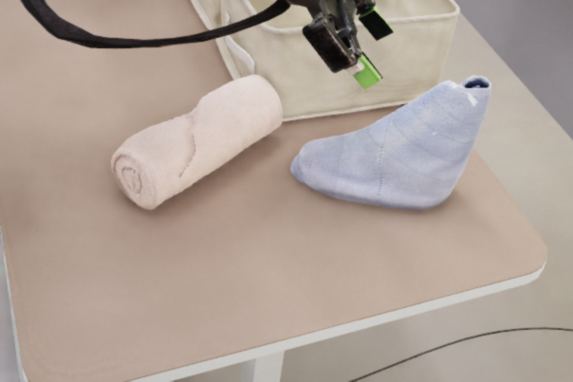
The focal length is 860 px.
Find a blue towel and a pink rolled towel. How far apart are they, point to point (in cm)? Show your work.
Blue towel: pixel (430, 133), depth: about 98.0 cm
Pink rolled towel: pixel (145, 162), depth: about 94.3 cm
Gap in the image plane: about 31.7 cm
Depth gap = 98.0 - 94.3 = 3.7 cm
Distance = sqrt(gap in the image plane^2 + depth gap^2) = sqrt(31.7^2 + 3.7^2) = 31.9 cm
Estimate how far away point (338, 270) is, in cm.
96.0
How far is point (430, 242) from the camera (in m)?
1.018
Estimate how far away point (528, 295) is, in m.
2.180
